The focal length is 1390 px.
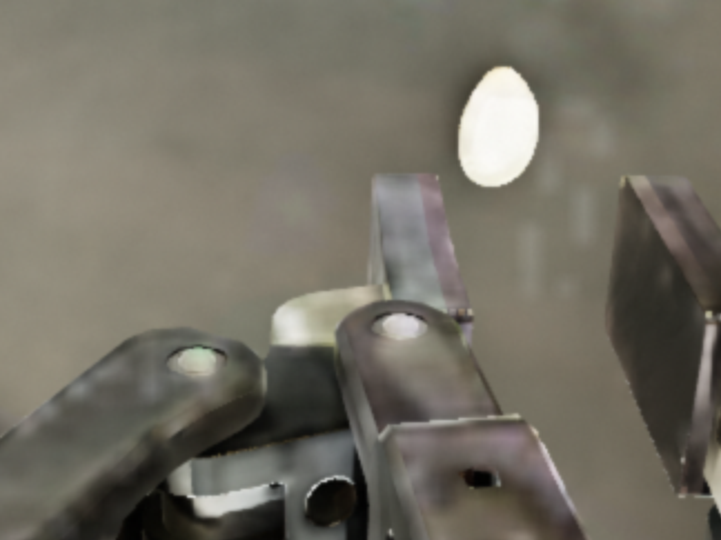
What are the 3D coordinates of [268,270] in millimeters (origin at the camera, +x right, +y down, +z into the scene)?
(-15, 0, 224)

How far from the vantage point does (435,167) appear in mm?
218

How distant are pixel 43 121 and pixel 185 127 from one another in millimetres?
22

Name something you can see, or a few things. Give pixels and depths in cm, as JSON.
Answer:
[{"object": "seed", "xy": [499, 107], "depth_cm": 21.0}]

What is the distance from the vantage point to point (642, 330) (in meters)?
0.158

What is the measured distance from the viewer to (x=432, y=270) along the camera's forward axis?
142mm

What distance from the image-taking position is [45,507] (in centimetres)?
9.9

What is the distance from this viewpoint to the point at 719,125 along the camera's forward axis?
0.218 meters

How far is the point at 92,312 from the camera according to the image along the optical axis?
0.225 metres

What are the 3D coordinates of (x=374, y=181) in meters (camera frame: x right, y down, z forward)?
(0.002, -0.010, 0.162)

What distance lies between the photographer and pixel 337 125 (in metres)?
0.214

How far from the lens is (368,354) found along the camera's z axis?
120 mm

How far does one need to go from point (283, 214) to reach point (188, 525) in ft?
0.339

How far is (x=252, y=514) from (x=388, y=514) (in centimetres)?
2.6

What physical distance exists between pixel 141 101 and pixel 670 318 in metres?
0.097
